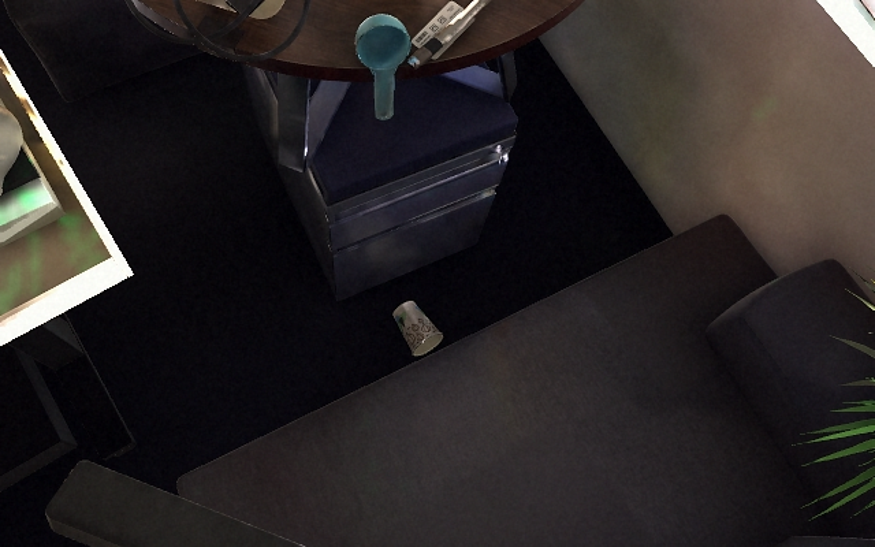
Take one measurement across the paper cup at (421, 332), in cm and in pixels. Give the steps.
Actual size ≈ 13.5 cm
Edge pixels: (406, 302), (430, 350)
Size in the image = √((430 - 406)² + (350 - 302)²) = 54 px
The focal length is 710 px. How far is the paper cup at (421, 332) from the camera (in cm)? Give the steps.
Distance = focal length · actual size / size in the image = 710 · 13.5 / 54 = 177.5 cm
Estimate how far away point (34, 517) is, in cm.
153.5
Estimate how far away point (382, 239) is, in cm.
151.4
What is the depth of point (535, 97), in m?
2.052
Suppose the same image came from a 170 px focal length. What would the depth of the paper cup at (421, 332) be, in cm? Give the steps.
Distance = focal length · actual size / size in the image = 170 · 13.5 / 54 = 42.5 cm
